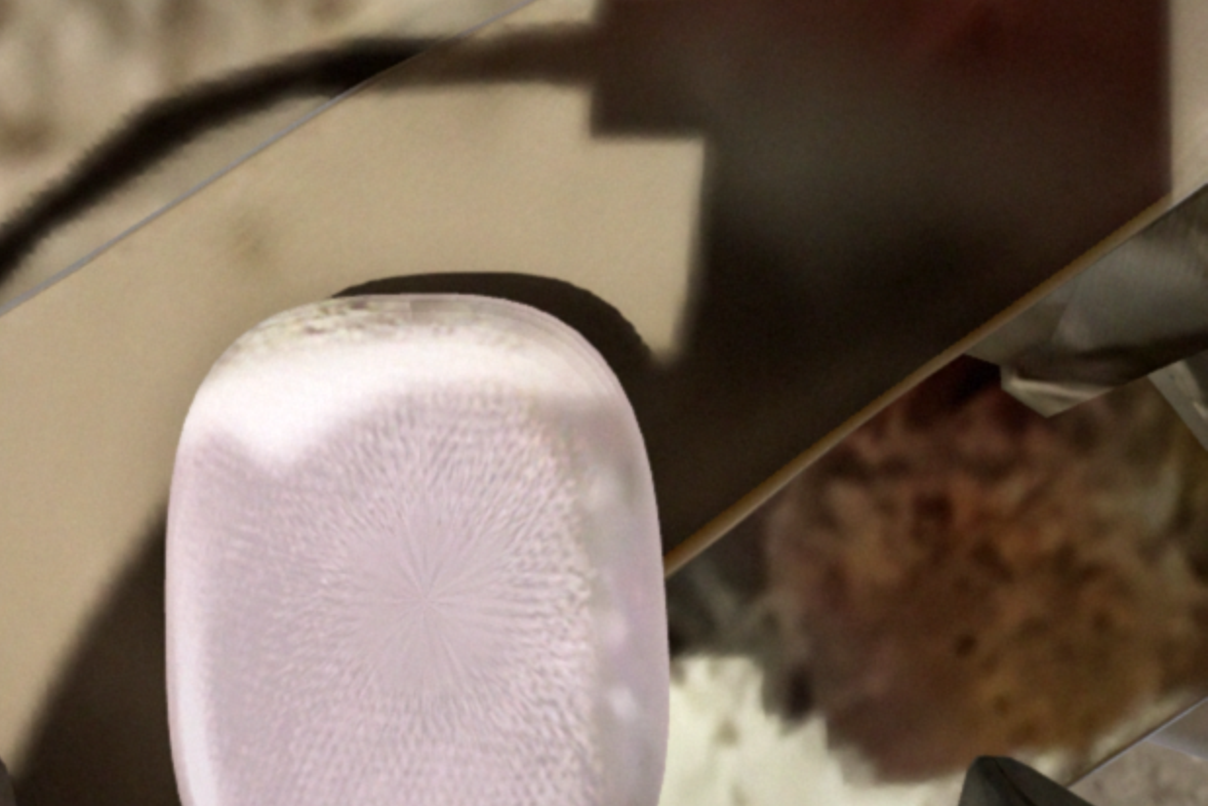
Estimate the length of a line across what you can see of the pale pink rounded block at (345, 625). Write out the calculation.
Physical size ≈ 4.7 cm
Opposite edges: (165, 625), (667, 625)
Size in the image = 667 - 165 = 502 px
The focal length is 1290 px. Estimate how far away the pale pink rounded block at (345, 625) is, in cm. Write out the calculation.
Distance = focal length × physical size / size in the image = 1290 × 4.7 / 502 = 12.1 cm
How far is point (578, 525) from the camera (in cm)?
12.0
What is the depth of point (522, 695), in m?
0.116
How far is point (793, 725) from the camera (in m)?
0.295
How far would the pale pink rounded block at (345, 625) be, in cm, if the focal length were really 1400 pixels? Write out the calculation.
Distance = focal length × physical size / size in the image = 1400 × 4.7 / 502 = 13.1 cm
